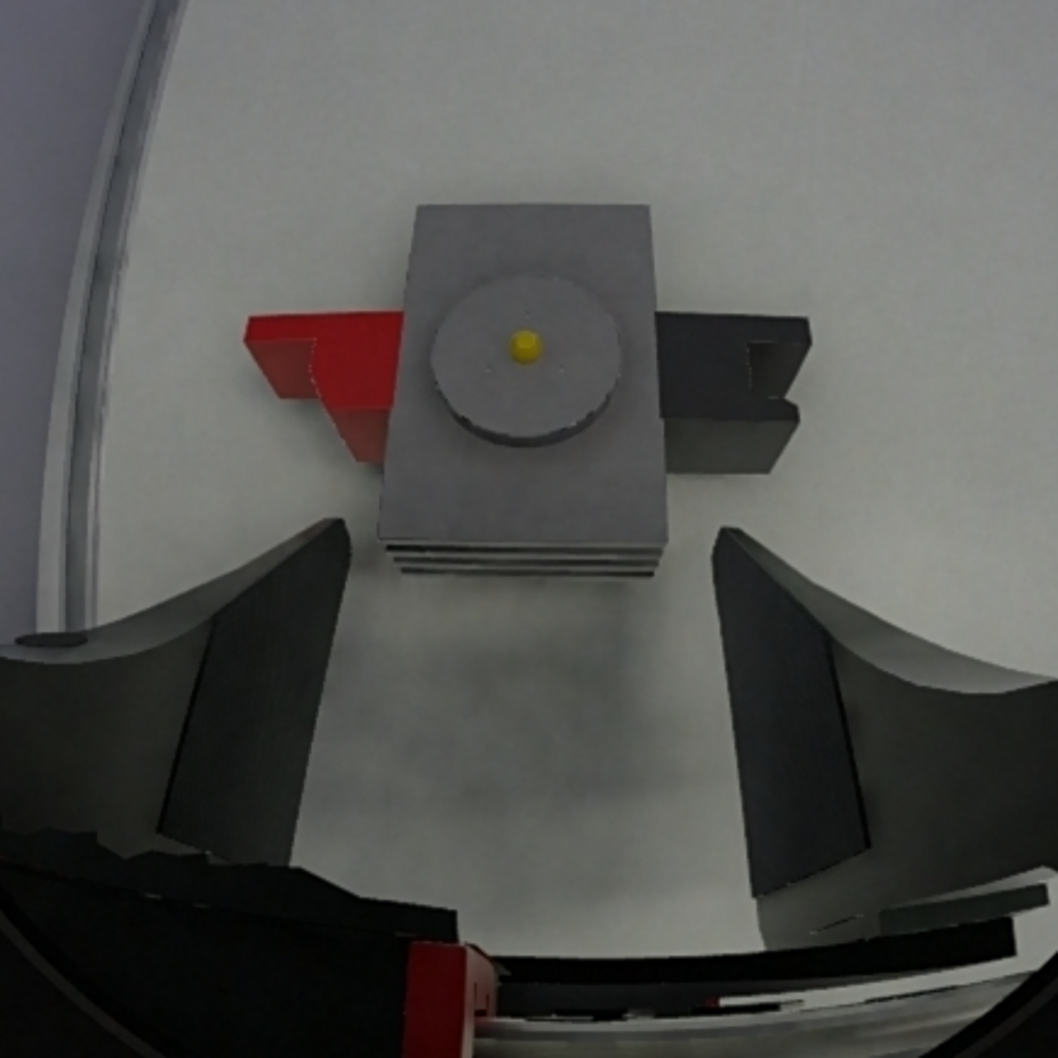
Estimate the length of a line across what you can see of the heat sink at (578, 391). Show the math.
Physical size ~ 11.8 cm
Edge pixels: (274, 391), (788, 391)
Size in pixels = 788 - 274 = 514 px
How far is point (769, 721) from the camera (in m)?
0.114
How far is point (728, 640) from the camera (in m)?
0.141
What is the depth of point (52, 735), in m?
0.061
